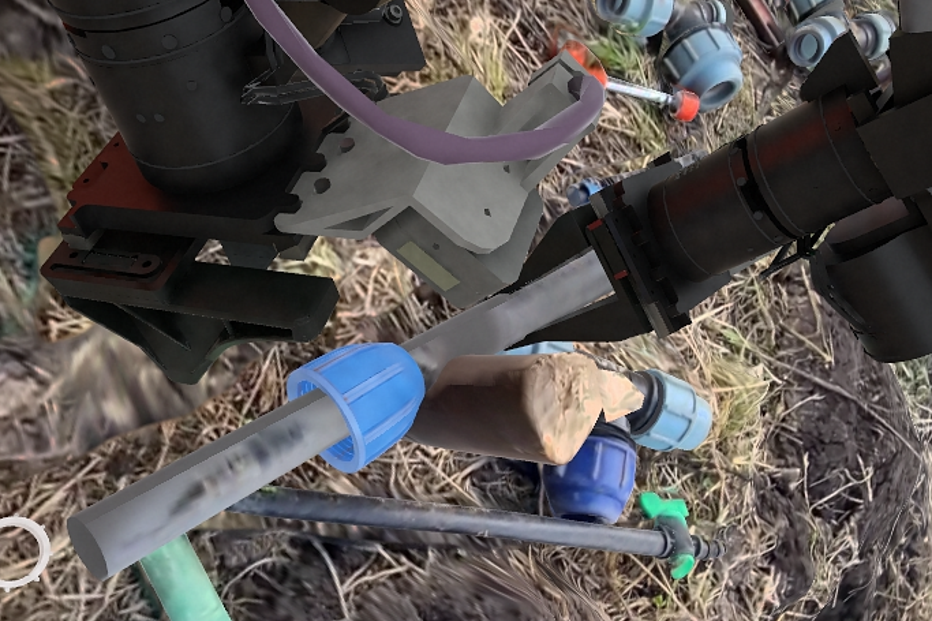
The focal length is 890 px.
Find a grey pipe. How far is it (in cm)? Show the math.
Pixel: (133, 513)
Opposite edges: (76, 554), (340, 412)
Apparent size = sqrt((340 - 76)^2 + (554 - 412)^2) = 300 px
Physical size: about 11.7 cm
Depth = focal length * physical size / apparent size = 890 * 11.7 / 300 = 34.7 cm
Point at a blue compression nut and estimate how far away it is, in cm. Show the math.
Pixel: (378, 393)
Opposite edges: (334, 349), (389, 447)
Apparent size = sqrt((389 - 334)^2 + (447 - 349)^2) = 112 px
Physical size: about 5.2 cm
Depth = focal length * physical size / apparent size = 890 * 5.2 / 112 = 41.3 cm
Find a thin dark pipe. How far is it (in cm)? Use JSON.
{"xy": [386, 513], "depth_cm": 51.7}
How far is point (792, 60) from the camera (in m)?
1.000
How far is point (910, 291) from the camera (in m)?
0.402
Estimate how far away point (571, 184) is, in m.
0.710
